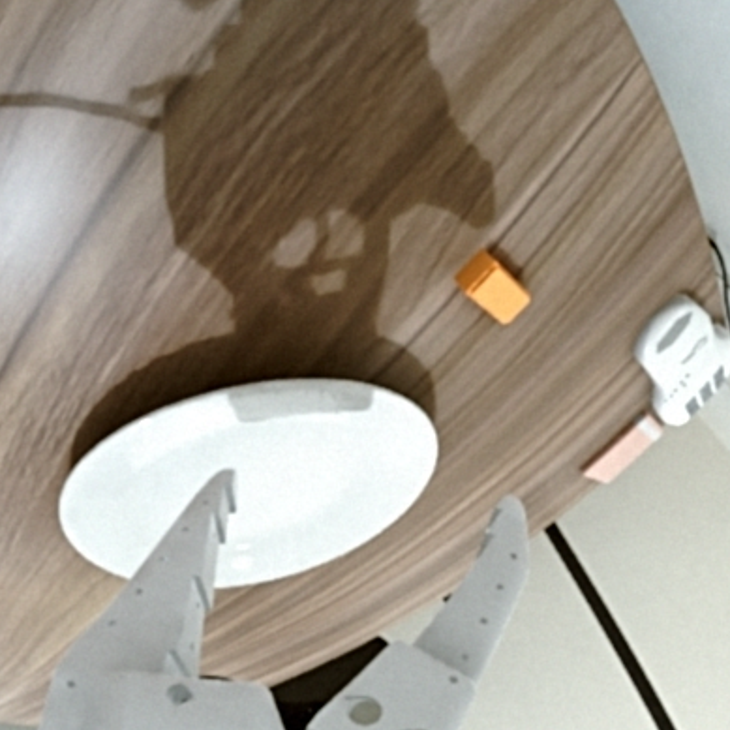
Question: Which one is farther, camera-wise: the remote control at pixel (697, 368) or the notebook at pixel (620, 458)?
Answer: I think the notebook.

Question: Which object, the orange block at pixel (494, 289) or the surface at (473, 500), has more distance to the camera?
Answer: The surface at (473, 500) is the more distant one.

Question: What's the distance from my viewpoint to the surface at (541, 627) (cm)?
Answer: 159.0cm.

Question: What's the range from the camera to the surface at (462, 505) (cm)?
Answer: About 35.2cm from the camera.

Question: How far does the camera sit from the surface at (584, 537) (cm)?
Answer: Its depth is about 160.9cm.

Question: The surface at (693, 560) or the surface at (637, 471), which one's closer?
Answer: The surface at (693, 560), it seems.

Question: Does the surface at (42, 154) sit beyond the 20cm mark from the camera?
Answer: no

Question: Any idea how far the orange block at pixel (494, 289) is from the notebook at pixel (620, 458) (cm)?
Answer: 32.2cm

